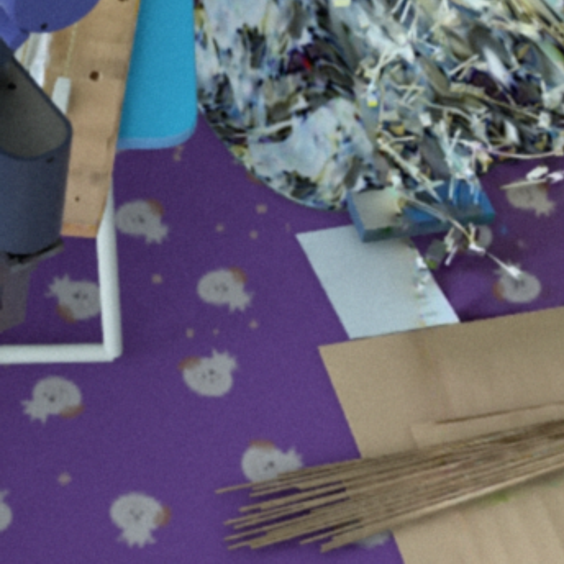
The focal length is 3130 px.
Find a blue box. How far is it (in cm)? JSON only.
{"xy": [369, 217], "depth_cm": 250.2}
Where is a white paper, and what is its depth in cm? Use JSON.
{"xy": [363, 277], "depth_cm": 247.7}
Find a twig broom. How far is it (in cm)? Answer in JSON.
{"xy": [425, 492], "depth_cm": 232.5}
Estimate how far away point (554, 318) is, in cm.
247.2
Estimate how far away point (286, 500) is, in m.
2.304
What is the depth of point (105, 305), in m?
2.347
